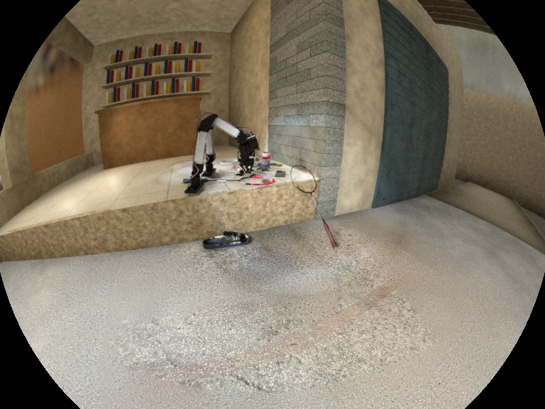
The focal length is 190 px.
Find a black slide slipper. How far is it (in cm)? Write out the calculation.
Location: (229, 238)
Endpoints: (202, 241), (248, 236)
Span in pixels = √((248 − 202)² + (241 − 236)²) = 46 px
Real span ≈ 30.1 cm
Distance from the camera = focal length × real span ÷ span in pixels = 190 × 30.1 ÷ 46 = 124.3 cm
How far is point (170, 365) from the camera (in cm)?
43.3
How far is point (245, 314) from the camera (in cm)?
70.6
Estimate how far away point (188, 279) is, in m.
0.869
